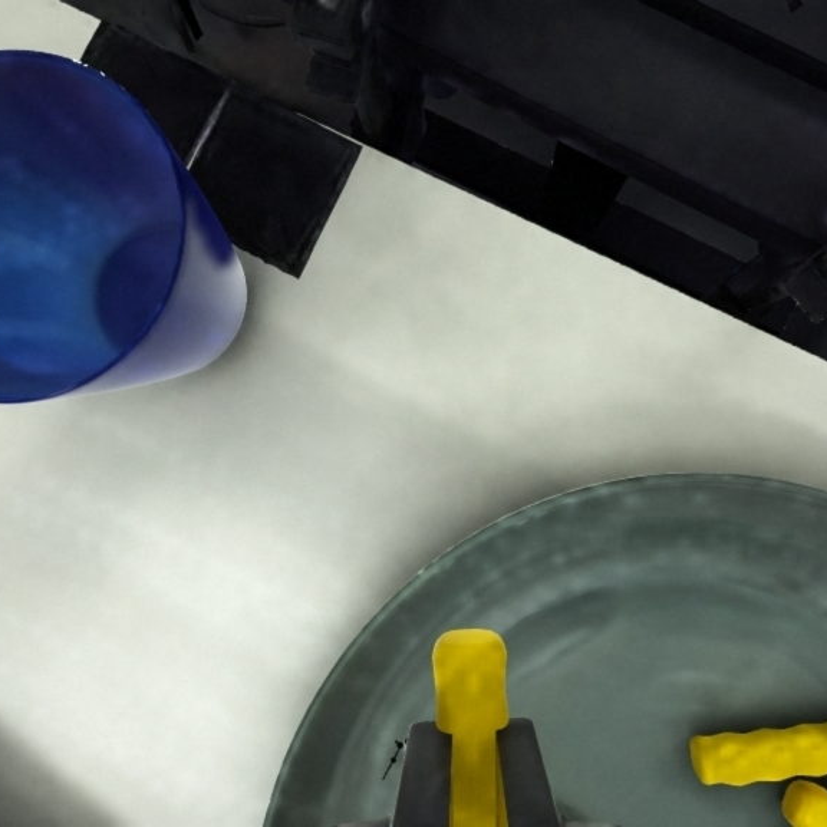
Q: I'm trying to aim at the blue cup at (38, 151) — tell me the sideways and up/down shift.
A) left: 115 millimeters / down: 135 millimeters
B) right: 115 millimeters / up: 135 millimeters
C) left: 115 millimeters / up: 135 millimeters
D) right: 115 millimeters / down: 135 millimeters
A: C) left: 115 millimeters / up: 135 millimeters
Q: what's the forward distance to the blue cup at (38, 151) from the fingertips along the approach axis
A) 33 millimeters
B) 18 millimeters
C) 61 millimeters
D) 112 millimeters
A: C) 61 millimeters
